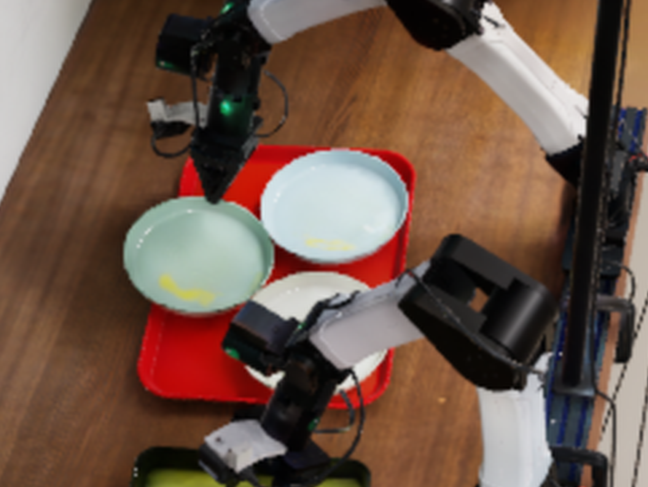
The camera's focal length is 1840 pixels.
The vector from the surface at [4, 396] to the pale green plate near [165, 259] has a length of 0.3 meters.
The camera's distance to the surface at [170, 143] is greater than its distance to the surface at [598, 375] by 0.3 meters.
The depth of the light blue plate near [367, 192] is 2.3 meters.
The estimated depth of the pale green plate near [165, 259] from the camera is 2.3 meters.
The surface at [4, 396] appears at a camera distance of 2.2 meters.
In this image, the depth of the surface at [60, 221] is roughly 2.4 meters.
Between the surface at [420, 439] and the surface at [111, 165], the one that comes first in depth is the surface at [420, 439].
